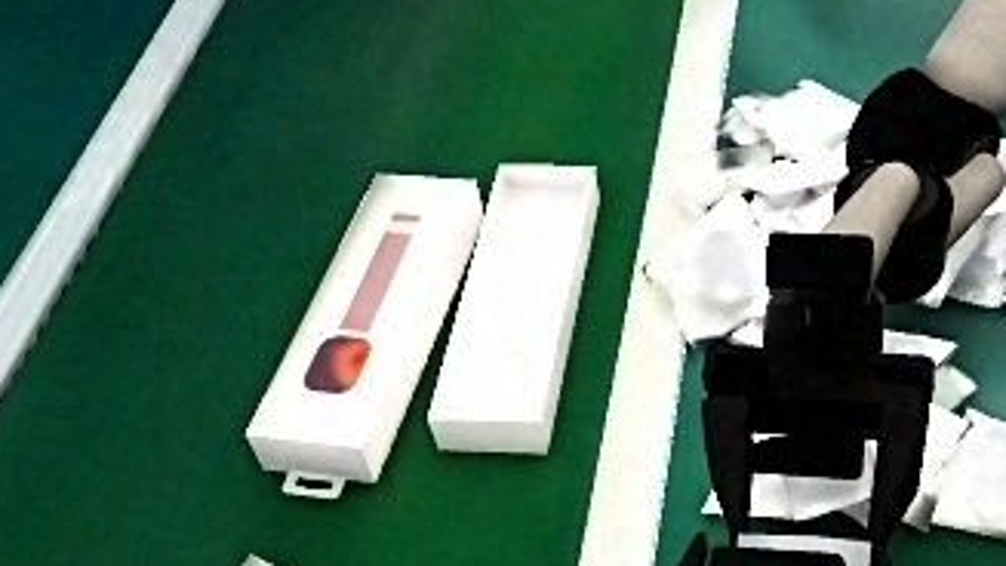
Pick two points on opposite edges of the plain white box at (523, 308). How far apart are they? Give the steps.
Real size ≈ 7.7 cm
Edge pixels: (462, 296), (575, 319)
Size in pixels = √((575 - 462)² + (319 - 296)²) = 115 px
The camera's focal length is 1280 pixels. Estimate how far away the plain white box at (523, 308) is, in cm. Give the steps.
Distance = focal length × real size / size in pixels = 1280 × 7.7 / 115 = 85.7 cm
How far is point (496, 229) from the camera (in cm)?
89.8
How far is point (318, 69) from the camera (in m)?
1.06
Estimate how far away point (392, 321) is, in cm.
81.6
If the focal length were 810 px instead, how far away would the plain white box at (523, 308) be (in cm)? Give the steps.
Distance = focal length × real size / size in pixels = 810 × 7.7 / 115 = 54.2 cm
